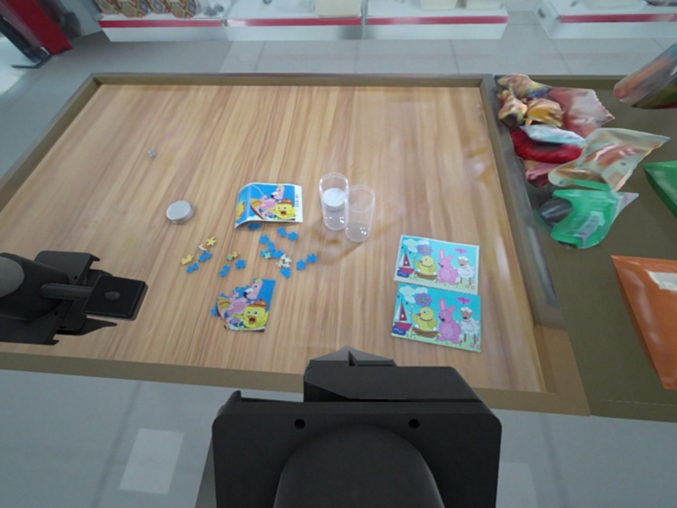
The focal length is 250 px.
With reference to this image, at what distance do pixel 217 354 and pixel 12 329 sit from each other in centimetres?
24.1

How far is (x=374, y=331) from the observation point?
0.446 meters

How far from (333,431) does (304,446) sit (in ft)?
0.038

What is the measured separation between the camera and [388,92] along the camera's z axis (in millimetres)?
748

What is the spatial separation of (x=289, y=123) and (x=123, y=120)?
499mm

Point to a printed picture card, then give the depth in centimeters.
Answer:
[451, 258], 50.3 centimeters

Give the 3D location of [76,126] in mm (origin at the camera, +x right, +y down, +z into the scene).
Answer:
(-766, -372, 728)

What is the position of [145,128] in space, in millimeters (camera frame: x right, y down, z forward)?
(-554, -359, 713)

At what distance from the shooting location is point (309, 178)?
23.98 inches

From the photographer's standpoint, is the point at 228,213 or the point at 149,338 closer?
the point at 149,338

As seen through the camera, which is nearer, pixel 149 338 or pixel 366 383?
pixel 366 383

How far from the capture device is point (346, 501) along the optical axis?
6.3 cm

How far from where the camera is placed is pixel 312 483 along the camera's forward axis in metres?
0.071

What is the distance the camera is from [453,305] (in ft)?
1.508

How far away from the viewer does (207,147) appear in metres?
0.671

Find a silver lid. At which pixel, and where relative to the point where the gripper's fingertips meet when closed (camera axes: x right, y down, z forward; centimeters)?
(181, 213), offset (-36.0, -16.7, 36.9)

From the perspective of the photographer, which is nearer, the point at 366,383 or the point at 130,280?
the point at 366,383

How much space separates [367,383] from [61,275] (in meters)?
0.358

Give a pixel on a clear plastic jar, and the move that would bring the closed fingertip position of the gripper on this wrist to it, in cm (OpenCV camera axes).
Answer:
(365,198), offset (4.5, -18.2, 28.3)

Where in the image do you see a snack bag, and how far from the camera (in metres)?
[584, 235], 0.490 metres

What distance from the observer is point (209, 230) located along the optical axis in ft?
1.815
